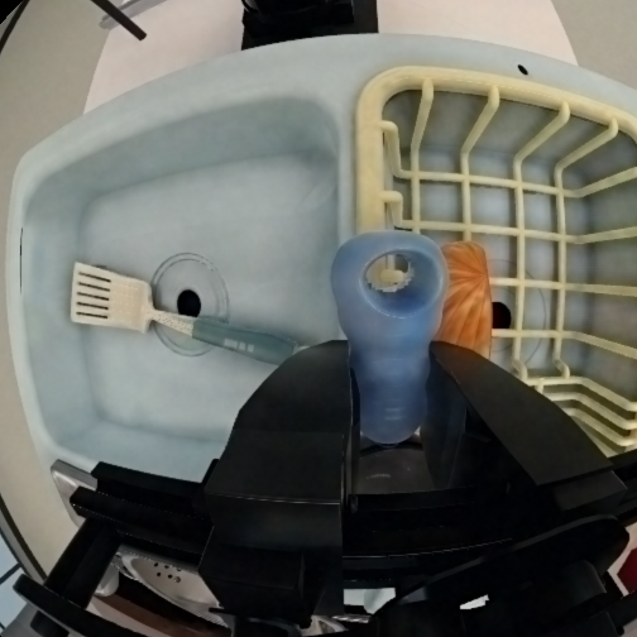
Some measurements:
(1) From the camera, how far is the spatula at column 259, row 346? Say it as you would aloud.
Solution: sixteen centimetres
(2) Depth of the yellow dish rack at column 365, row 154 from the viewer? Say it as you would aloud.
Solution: nine centimetres
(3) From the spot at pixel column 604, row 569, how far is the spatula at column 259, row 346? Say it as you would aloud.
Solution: sixteen centimetres
